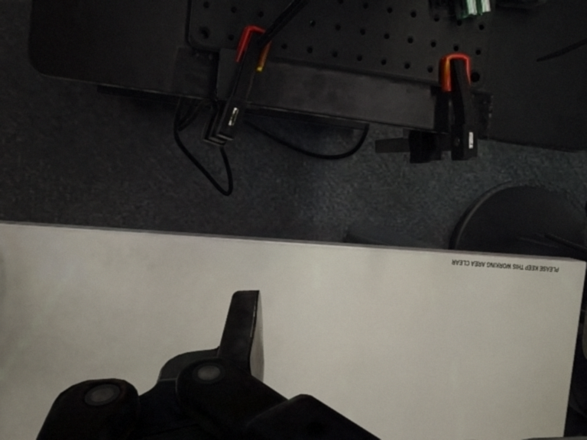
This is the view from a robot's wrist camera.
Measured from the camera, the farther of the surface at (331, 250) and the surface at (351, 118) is the surface at (331, 250).
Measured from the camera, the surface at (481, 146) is 153.6 cm away.
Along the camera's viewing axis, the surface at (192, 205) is 139.2 cm out.
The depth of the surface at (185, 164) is 137.9 cm.
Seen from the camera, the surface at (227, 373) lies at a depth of 10.9 cm.
